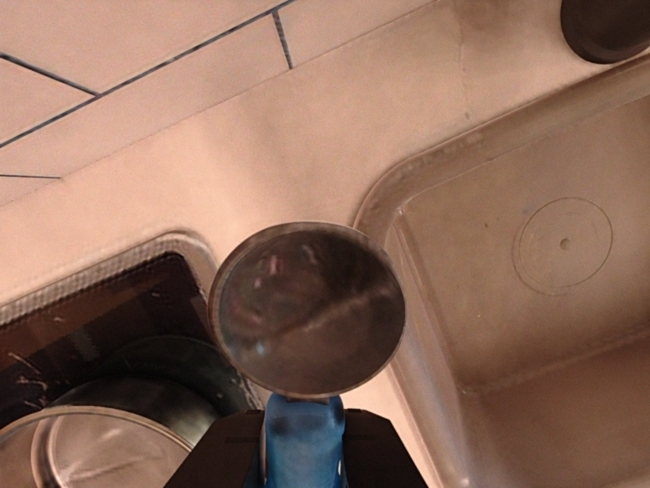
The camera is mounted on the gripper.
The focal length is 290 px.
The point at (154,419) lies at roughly 0.10 meters from the camera.
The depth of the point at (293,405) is 0.06 meters.
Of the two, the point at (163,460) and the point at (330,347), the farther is the point at (163,460).
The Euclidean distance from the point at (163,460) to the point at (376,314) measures 0.14 meters.
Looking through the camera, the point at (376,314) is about 0.06 meters away.
